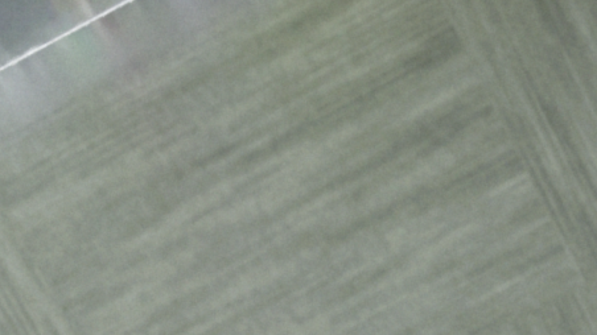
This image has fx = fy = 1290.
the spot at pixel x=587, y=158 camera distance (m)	1.68
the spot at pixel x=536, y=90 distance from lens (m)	1.67
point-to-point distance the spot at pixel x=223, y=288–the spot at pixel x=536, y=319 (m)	0.42
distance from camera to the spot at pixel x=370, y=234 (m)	1.67
